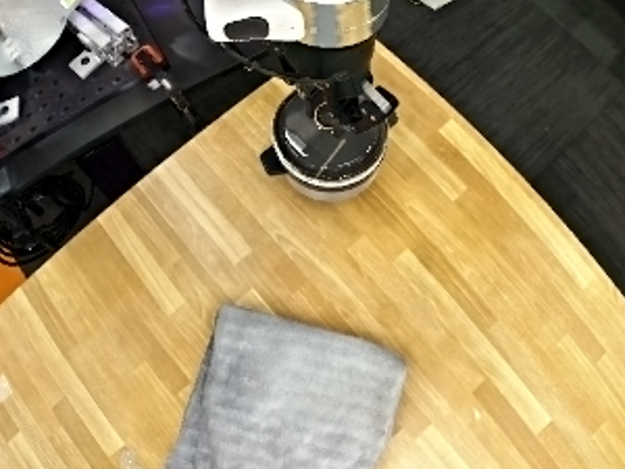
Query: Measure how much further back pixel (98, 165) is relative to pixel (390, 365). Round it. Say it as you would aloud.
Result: twenty-six centimetres
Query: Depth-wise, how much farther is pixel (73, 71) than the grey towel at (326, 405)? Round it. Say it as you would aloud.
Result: eight centimetres
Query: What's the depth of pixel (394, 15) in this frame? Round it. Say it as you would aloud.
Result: one hundred fifty-seven centimetres
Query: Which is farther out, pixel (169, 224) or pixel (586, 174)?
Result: pixel (586, 174)
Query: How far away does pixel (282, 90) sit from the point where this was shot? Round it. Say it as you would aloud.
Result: sixty-five centimetres
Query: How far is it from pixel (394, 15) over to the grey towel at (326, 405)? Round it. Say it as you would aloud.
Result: one hundred forty centimetres
